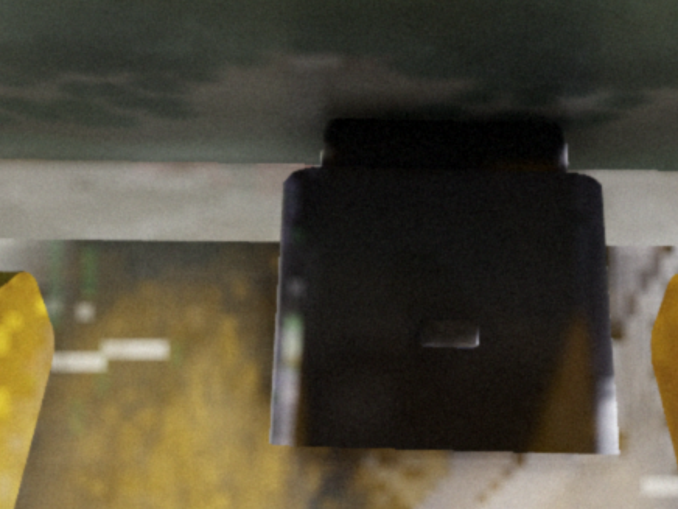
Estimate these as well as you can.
Are you pointing at the small black box at column 507, row 273 closely enough that the miss is under 1.1 centimetres? (Y/N) N
How much reach is still needed along the approach axis to get level with the small black box at column 507, row 273 (cm)? 1.3 centimetres
In image terms, is the spot at column 218, row 212 left of the end effector? (Y/N) Y
Report the distance the spot at column 218, row 212 lies ahead of the fingertips along the gripper's heading. (in cm) 10.0 centimetres
